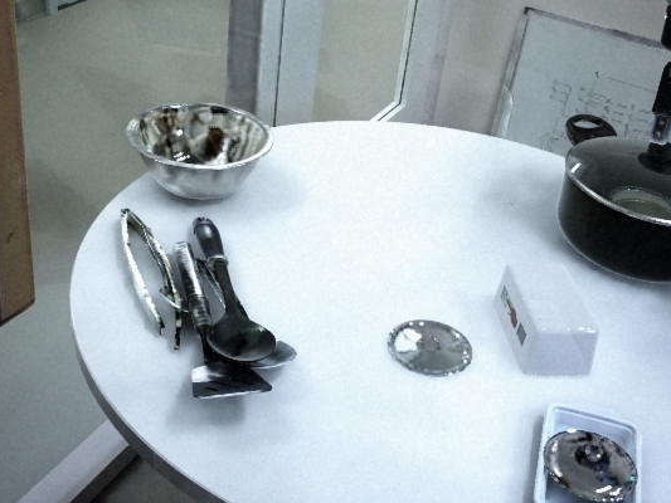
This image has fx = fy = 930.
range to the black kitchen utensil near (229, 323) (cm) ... 104.5
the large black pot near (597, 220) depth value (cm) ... 120.8
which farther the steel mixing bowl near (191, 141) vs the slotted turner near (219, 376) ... steel mixing bowl
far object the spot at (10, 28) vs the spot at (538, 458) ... spot at (538, 458)
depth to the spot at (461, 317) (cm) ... 112.8
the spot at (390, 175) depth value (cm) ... 140.9
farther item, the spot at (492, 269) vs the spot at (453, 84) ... spot at (453, 84)
